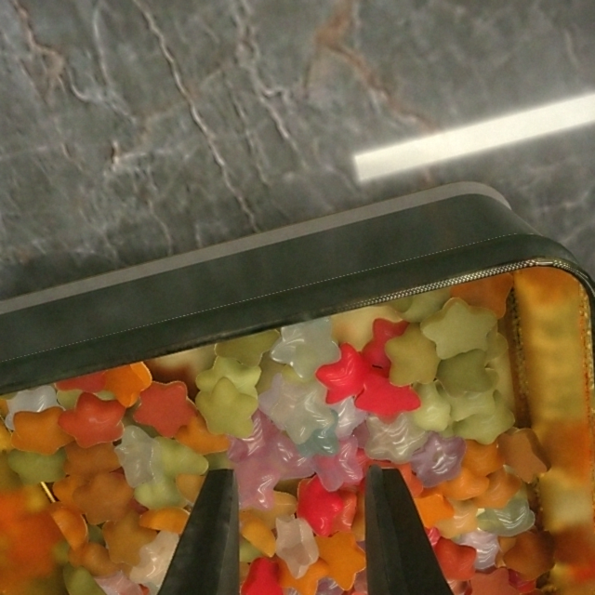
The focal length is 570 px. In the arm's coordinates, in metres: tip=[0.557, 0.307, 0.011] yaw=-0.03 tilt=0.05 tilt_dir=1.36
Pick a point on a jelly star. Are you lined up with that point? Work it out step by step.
Jelly star: at (519, 457)
Going straight down, the gripper lands at: (300, 357)
Error right in the picture ≈ 0.071 m
Error up in the picture ≈ -0.040 m
Picture right, in the arm's axes = (cos(yaw), sin(yaw)) = (cos(-0.03), sin(-0.03)) = (1.000, -0.030)
Picture up, in the arm's axes = (-sin(yaw), cos(yaw)) = (0.030, 1.000)
Move = error right × picture right + error up × picture up = 0.071 × (1.000, -0.030) + (-0.040) × (0.030, 1.000) = (0.070, -0.042) m
Goal = tip + move = (0.557, 0.307) + (0.070, -0.042) = (0.627, 0.265) m
Distance to move = √(0.070² + (-0.042)²) = 0.082 m
Lined up (within 0.02 m)? 0.082 ≥ 0.02, so no
